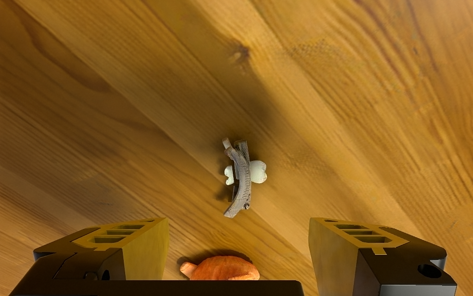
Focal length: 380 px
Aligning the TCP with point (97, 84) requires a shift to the left.
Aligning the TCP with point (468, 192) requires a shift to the right.
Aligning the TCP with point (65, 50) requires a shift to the left.
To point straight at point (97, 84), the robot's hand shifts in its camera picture up.
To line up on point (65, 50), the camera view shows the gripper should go up.
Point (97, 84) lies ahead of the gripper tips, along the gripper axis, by 3.3 cm.
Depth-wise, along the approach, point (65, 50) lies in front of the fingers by 2.6 cm.
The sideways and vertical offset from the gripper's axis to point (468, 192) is 14.4 cm to the right and 1.1 cm down.
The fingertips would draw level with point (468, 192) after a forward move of 6.1 cm.
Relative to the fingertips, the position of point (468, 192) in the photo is higher.
